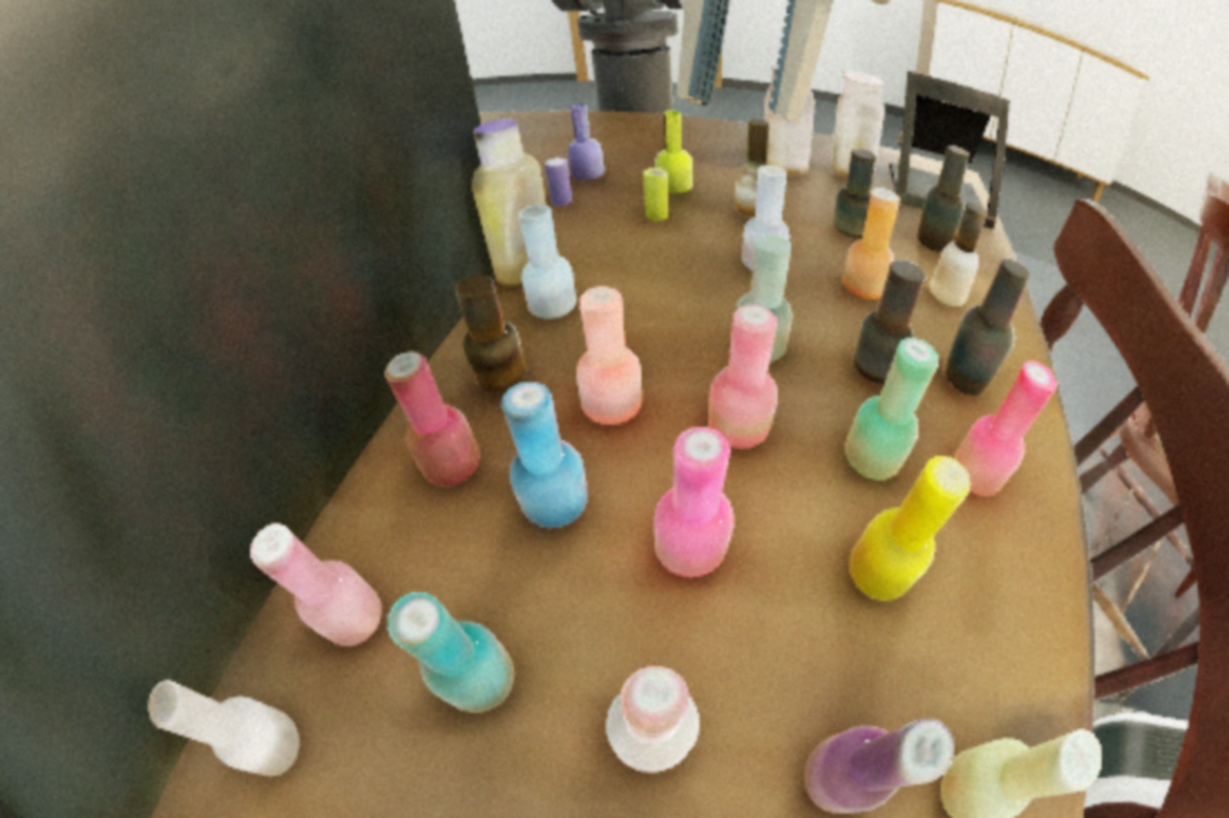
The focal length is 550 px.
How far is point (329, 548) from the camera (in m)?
0.244
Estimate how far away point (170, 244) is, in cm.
14.5
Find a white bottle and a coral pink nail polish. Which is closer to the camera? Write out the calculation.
White bottle: pixel (852, 110), depth: about 34.8 cm
Coral pink nail polish: pixel (608, 385), depth: about 24.5 cm
Comparison: 24.5 < 34.8
Closer to the camera: coral pink nail polish
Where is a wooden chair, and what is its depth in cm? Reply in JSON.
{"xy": [1160, 334], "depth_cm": 20.0}
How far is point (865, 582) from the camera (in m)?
0.190
